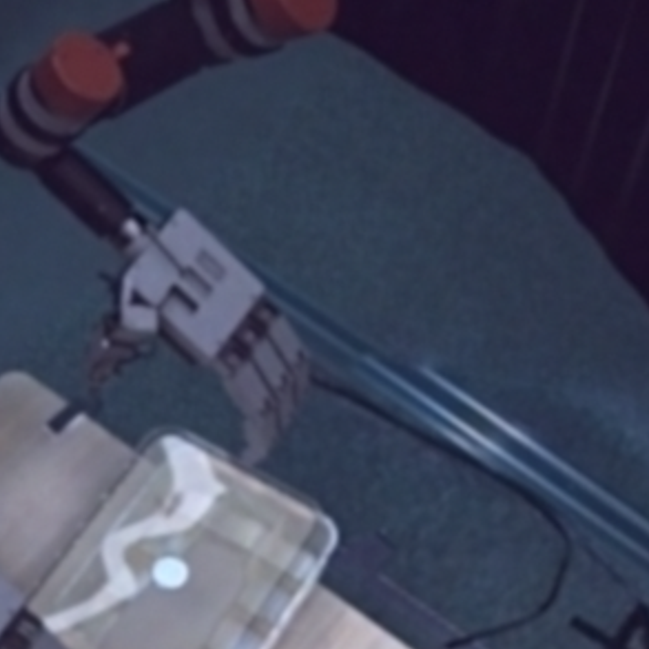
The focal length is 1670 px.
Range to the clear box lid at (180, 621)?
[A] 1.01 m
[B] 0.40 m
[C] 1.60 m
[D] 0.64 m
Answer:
[C]
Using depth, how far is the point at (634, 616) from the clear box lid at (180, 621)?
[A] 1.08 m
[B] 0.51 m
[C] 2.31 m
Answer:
[A]
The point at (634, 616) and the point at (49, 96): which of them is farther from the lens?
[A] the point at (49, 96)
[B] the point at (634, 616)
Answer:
[B]
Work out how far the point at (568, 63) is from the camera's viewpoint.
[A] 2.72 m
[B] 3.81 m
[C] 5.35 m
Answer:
[A]
